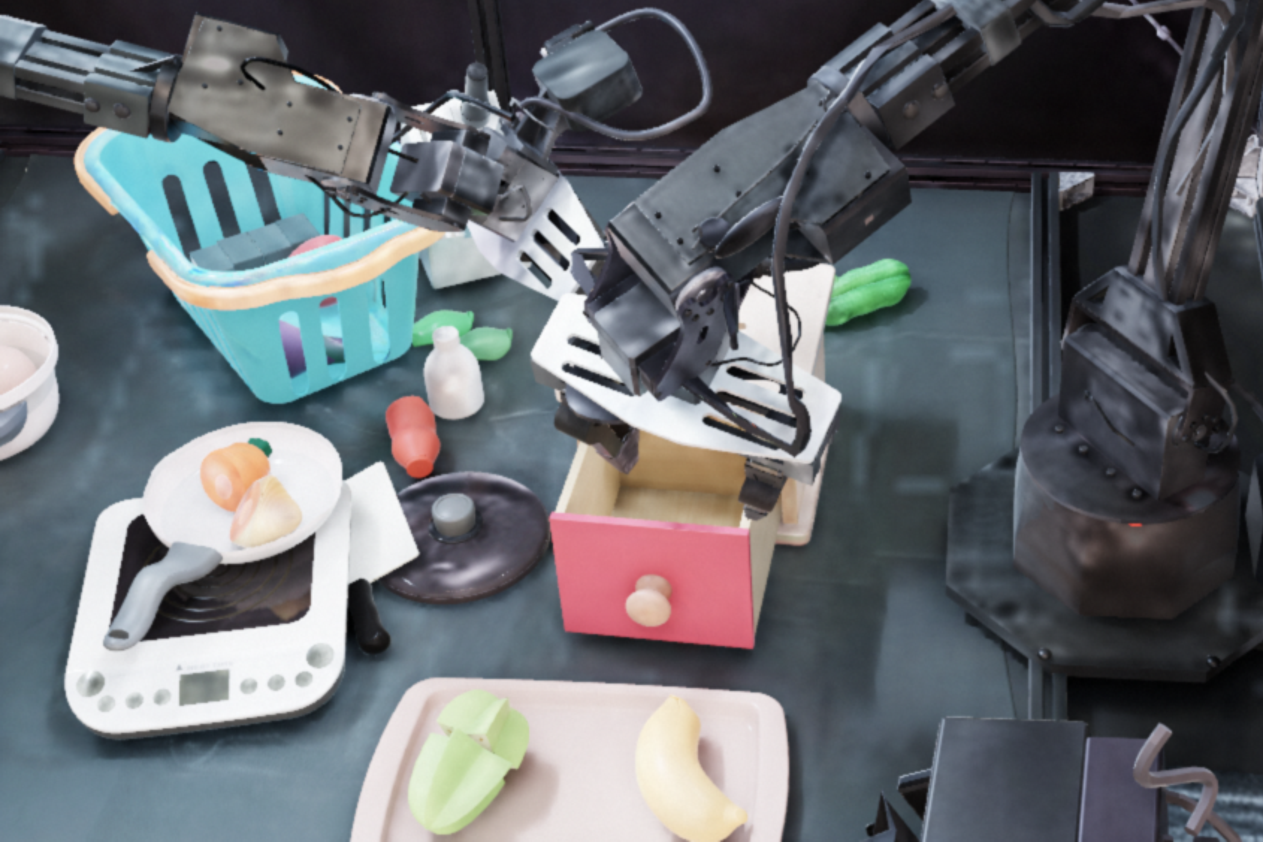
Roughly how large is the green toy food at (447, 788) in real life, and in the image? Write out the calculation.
True size: about 5.0 cm
Endpoints: (423, 826), (477, 743)
Size in the image = sqrt((477 - 423)^2 + (826 - 743)^2) = 99 px
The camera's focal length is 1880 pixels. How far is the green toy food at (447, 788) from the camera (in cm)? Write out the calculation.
Distance = focal length * true size / size in the image = 1880 * 5.0 / 99 = 94.9 cm
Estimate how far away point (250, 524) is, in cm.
108.5
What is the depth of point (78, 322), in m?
1.36
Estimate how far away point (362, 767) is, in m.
1.03
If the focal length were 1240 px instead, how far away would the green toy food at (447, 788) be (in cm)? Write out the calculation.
Distance = focal length * true size / size in the image = 1240 * 5.0 / 99 = 62.6 cm
